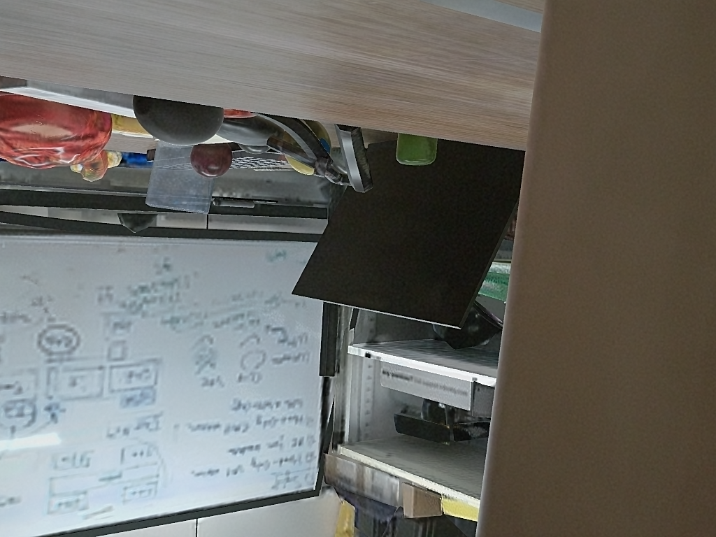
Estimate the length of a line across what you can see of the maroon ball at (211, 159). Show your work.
True size: about 5.1 cm
Edge pixels: (190, 161), (232, 159)
Size in the image = sqrt((232 - 190)^2 + (161 - 159)^2) = 42 px
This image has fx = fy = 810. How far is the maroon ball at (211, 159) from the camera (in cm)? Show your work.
Distance = focal length * true size / size in the image = 810 * 5.1 / 42 = 98.4 cm
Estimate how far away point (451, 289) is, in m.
0.739
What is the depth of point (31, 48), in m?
0.357
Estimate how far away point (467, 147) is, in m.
0.841
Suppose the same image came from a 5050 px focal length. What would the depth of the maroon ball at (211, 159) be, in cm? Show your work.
Distance = focal length * true size / size in the image = 5050 * 5.1 / 42 = 613.2 cm
